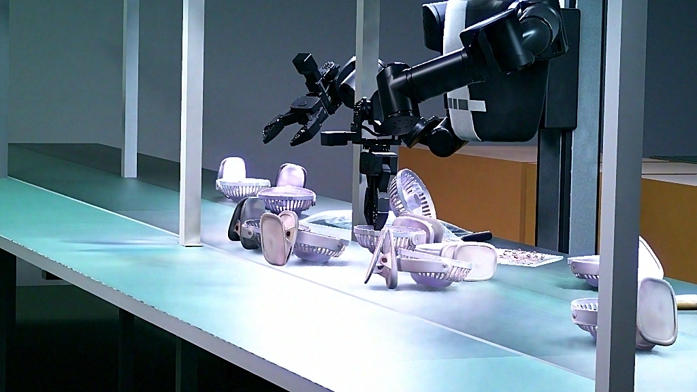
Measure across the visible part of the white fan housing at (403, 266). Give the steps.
Actual size: about 15.9 cm
Opposite edges: (373, 254), (448, 286)
Size in pixels = sqrt((448 - 373)^2 + (286 - 254)^2) = 82 px
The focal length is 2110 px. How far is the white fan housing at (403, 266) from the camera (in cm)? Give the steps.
Distance from the camera = focal length * actual size / size in pixels = 2110 * 15.9 / 82 = 409.1 cm
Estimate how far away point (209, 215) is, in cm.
555.2
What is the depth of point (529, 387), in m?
2.999
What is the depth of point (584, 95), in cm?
487.8
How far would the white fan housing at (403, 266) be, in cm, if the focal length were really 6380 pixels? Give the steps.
Distance from the camera = focal length * actual size / size in pixels = 6380 * 15.9 / 82 = 1237.1 cm
